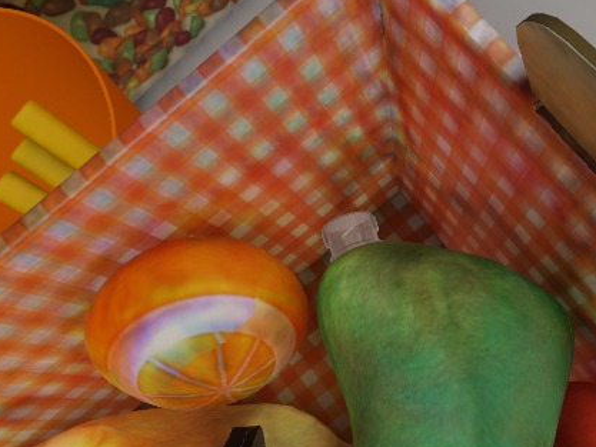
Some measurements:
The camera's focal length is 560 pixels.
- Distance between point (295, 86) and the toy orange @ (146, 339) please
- Approximately 6.7 cm.
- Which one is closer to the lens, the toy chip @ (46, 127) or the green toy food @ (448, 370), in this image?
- The green toy food.
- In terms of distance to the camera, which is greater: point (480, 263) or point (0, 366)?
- Point (0, 366).
